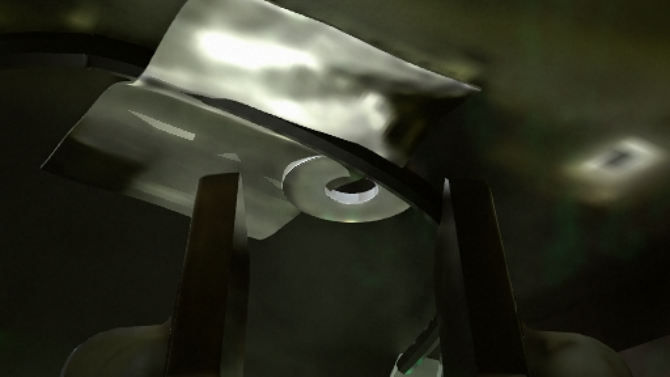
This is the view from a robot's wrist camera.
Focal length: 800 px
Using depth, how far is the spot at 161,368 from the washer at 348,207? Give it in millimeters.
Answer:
about 48 millimetres
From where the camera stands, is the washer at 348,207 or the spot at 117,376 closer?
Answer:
the spot at 117,376
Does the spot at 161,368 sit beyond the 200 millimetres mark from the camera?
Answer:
no
